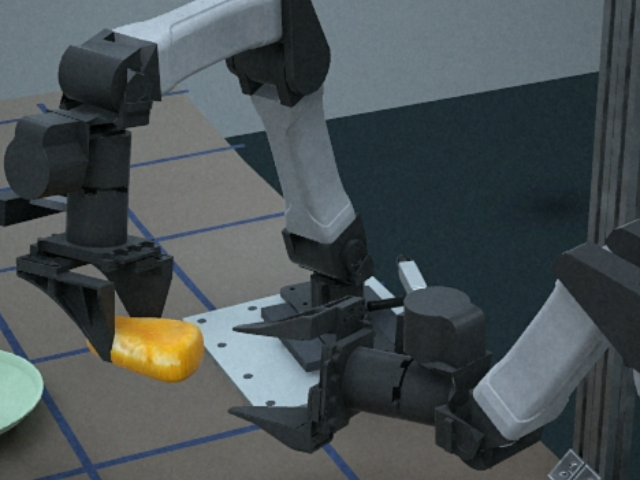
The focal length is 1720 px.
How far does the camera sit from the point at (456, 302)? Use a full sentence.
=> Seen from the camera, the point at (456, 302) lies at a depth of 1.5 m.
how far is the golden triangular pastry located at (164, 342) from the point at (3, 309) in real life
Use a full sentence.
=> The point at (3, 309) and the golden triangular pastry located at (164, 342) are 0.6 m apart.
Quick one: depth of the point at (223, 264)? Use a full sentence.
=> From the viewpoint of this photo, the point at (223, 264) is 2.2 m away.
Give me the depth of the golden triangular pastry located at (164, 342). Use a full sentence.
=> The scene depth at the golden triangular pastry located at (164, 342) is 1.5 m.
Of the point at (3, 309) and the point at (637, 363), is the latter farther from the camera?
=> no
